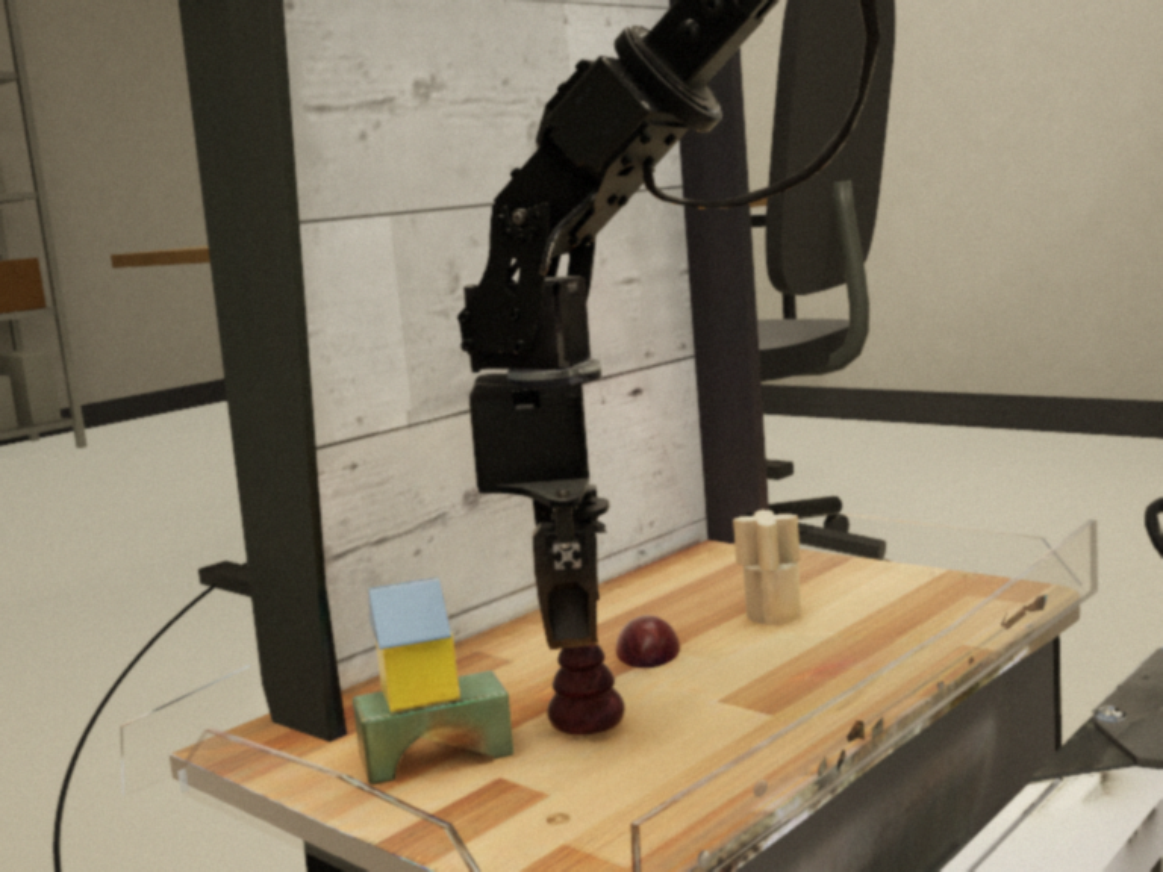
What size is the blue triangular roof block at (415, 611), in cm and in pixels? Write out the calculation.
True size ≈ 3.1 cm
Opposite edges: (369, 619), (445, 607)
Size in pixels = sqrt((445 - 369)^2 + (619 - 607)^2) = 77 px
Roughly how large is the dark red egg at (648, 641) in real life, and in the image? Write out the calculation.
True size ≈ 3.2 cm
Opposite edges: (616, 641), (679, 641)
Size in pixels = 679 - 616 = 63 px
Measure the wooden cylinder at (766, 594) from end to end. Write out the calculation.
True size ≈ 2.8 cm
Opposite edges: (745, 596), (799, 592)
Size in pixels = sqrt((799 - 745)^2 + (596 - 592)^2) = 54 px
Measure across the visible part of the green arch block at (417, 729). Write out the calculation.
True size ≈ 6.3 cm
Opposite edges: (357, 741), (510, 712)
Size in pixels = sqrt((510 - 357)^2 + (741 - 712)^2) = 156 px
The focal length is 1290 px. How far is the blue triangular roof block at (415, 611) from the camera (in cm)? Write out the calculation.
Depth = focal length * true size / size in pixels = 1290 * 3.1 / 77 = 51.9 cm
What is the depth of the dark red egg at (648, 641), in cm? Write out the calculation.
Depth = focal length * true size / size in pixels = 1290 * 3.2 / 63 = 65.5 cm
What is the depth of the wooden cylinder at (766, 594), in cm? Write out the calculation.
Depth = focal length * true size / size in pixels = 1290 * 2.8 / 54 = 66.9 cm
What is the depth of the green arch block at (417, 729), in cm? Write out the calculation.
Depth = focal length * true size / size in pixels = 1290 * 6.3 / 156 = 52.1 cm
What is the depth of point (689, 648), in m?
0.649
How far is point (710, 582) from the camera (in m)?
0.754
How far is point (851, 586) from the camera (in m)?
0.723
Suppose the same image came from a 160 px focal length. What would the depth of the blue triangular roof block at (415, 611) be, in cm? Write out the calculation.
Depth = focal length * true size / size in pixels = 160 * 3.1 / 77 = 6.4 cm
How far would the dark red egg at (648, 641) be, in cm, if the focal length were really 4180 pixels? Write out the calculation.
Depth = focal length * true size / size in pixels = 4180 * 3.2 / 63 = 212.3 cm
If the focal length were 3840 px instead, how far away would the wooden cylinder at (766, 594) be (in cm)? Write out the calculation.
Depth = focal length * true size / size in pixels = 3840 * 2.8 / 54 = 199.1 cm
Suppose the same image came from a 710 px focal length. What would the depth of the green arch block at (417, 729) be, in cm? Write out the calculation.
Depth = focal length * true size / size in pixels = 710 * 6.3 / 156 = 28.7 cm
